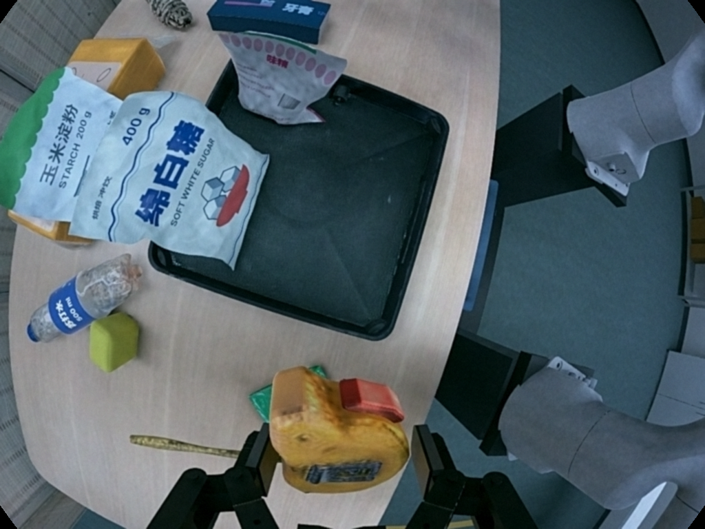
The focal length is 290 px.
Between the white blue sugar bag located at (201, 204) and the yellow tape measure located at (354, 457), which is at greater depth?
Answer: white blue sugar bag
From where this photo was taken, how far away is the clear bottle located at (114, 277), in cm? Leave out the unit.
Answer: 23.8
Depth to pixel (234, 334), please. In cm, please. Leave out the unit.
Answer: 31.2
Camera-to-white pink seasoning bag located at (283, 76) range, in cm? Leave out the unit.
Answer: 23.2
